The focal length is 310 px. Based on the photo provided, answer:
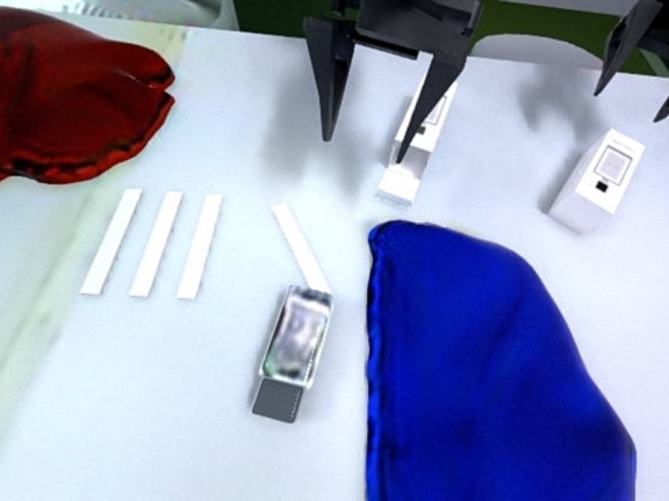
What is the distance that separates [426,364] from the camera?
0.22 meters

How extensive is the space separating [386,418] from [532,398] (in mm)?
102

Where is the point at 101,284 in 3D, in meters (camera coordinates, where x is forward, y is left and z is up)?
(0.284, 0.199, -0.030)

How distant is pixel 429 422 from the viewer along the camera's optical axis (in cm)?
20.4

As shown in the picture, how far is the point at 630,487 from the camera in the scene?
0.596ft

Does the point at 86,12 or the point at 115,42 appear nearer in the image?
the point at 115,42

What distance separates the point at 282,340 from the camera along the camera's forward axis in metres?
0.23

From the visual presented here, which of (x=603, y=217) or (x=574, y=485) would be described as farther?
(x=603, y=217)

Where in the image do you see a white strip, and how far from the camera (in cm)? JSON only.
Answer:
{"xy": [299, 240], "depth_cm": 30.7}

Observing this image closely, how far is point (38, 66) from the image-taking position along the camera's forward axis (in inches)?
12.56

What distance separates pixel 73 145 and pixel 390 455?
1.283 feet

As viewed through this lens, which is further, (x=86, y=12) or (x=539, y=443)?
(x=86, y=12)

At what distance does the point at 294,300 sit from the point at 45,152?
28.4 cm

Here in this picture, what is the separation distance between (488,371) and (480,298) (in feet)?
0.17

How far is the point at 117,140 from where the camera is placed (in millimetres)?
333

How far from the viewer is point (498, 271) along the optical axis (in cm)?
23.0

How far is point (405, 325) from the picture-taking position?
239mm

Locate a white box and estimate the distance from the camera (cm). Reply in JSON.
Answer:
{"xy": [613, 162], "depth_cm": 30.7}

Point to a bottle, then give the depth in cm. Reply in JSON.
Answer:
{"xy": [297, 327], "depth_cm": 23.4}

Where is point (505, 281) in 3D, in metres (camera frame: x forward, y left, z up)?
(0.227, -0.136, -0.024)
